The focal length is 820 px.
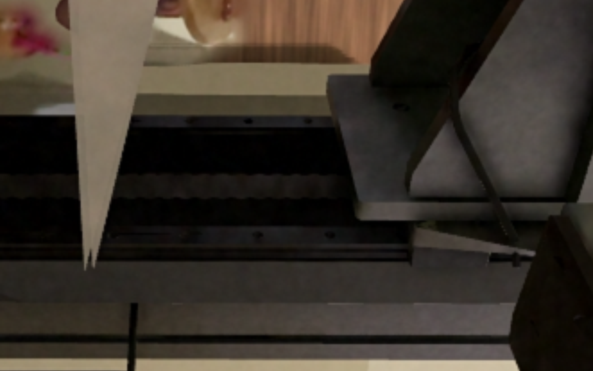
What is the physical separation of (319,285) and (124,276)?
0.110 meters

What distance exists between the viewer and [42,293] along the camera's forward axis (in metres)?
0.456

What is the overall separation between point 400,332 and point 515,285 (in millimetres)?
89

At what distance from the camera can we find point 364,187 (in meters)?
0.448

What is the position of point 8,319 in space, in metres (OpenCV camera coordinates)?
(-0.182, 0.085, 0.507)

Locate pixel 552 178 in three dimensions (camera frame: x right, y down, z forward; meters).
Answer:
(0.131, -0.004, 0.445)

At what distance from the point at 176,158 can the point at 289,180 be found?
90 millimetres

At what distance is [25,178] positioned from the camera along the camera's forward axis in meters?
0.492

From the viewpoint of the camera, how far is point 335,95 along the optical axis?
1.726 feet

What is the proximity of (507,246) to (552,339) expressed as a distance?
1.134 ft

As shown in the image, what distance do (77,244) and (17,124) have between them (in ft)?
0.444

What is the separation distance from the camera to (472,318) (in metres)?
0.537

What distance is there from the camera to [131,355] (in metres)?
0.474

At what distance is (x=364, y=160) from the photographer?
0.469 meters

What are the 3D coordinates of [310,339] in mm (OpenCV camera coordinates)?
(8, 100, 543)

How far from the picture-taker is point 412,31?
20.36 inches

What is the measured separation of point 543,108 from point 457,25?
4.67 inches

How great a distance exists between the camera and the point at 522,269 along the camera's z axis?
0.474 metres
